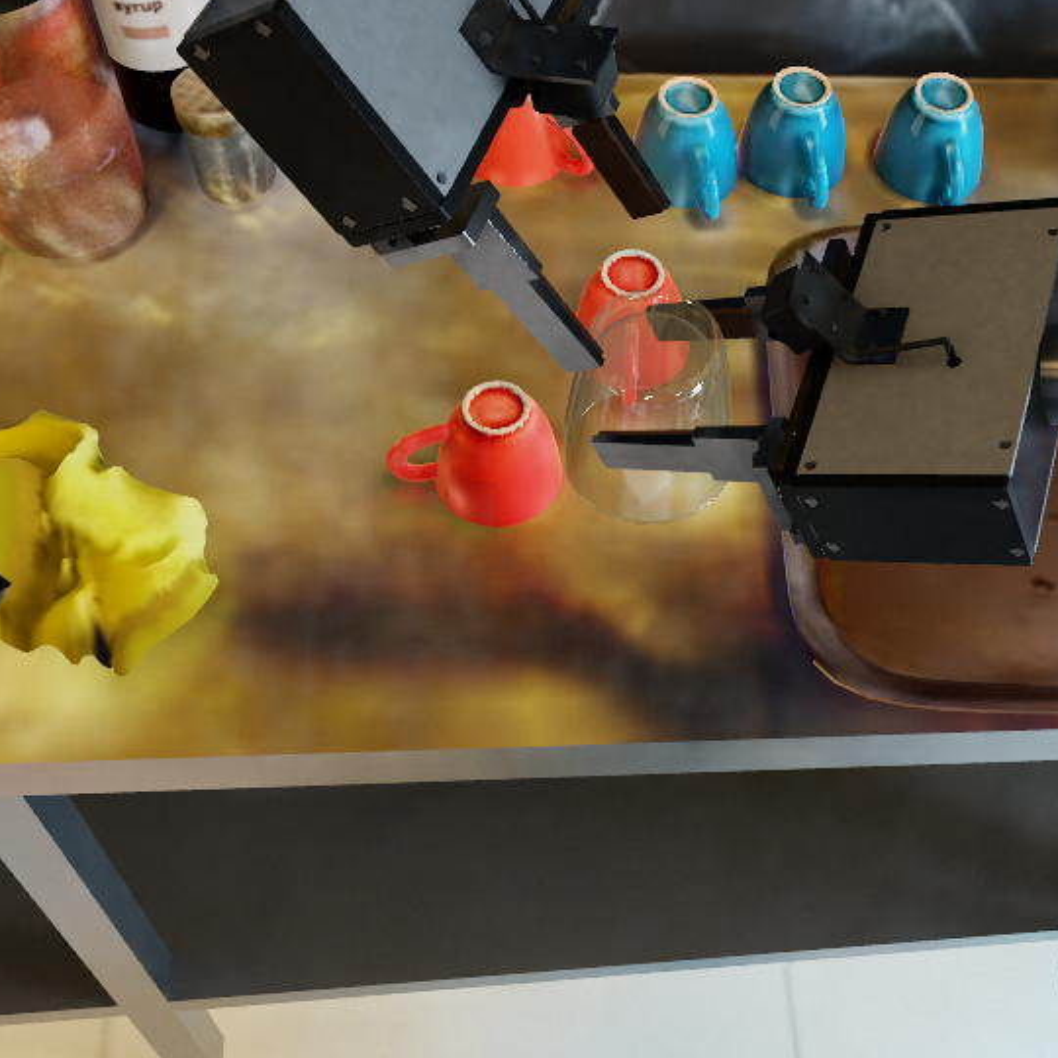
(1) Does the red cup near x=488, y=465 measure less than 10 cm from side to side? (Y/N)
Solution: Y
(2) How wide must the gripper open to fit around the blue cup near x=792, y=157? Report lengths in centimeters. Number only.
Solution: 6.1
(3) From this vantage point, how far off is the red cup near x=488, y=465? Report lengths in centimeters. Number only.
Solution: 75.9
